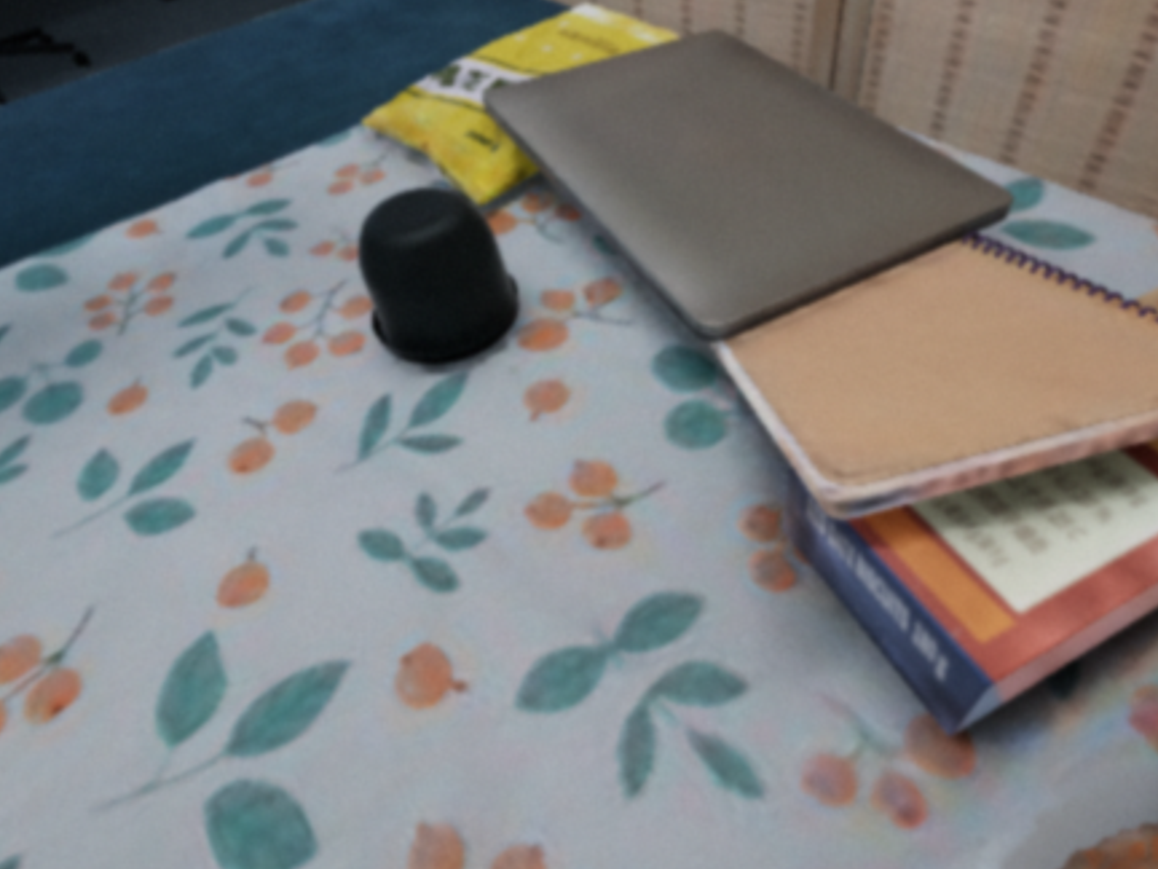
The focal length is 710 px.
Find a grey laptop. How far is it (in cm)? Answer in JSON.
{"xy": [682, 167], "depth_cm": 41.7}
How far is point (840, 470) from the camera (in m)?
0.237
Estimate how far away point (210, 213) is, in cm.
52.4
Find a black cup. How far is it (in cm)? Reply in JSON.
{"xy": [430, 269], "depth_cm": 35.2}
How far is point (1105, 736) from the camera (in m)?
0.241
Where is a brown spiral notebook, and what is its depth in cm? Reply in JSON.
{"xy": [1011, 331], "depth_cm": 28.7}
